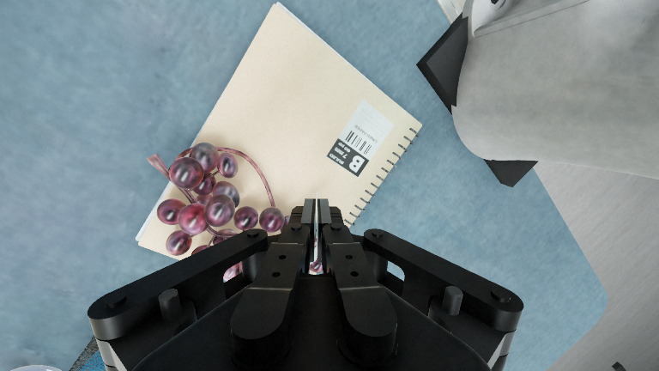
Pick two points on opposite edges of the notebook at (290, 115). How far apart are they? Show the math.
True size ~ 14.9 cm
Edges: (233, 73), (381, 182)
Apparent size = sqrt((381 - 233)**2 + (182 - 73)**2) = 184 px
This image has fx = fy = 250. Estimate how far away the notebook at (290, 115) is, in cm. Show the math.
Distance = focal length * true size / apparent size = 250 * 14.9 / 184 = 20.2 cm
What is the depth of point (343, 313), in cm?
6.2
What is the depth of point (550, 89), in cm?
15.8
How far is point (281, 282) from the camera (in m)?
0.07
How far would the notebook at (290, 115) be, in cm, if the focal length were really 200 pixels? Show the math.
Distance = focal length * true size / apparent size = 200 * 14.9 / 184 = 16.2 cm
